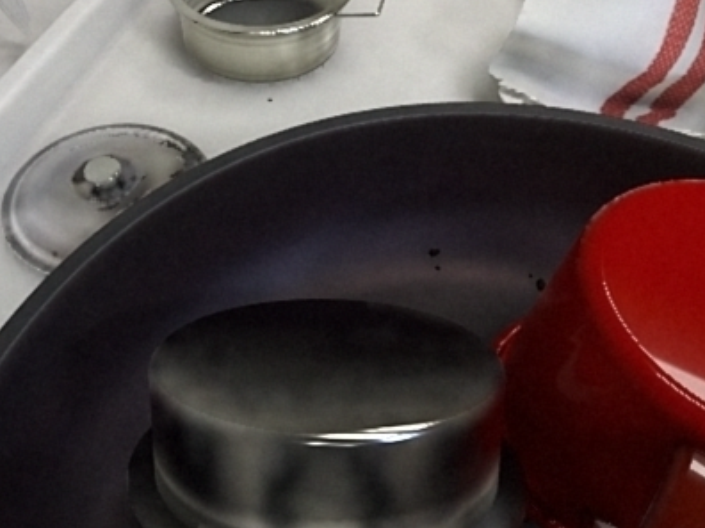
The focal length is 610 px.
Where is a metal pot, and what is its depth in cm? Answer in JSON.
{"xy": [346, 390], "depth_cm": 12.6}
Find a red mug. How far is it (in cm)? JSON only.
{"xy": [645, 384], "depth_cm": 12.9}
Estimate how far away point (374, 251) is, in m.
0.241
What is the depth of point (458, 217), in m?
0.242
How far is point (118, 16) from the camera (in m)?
0.343
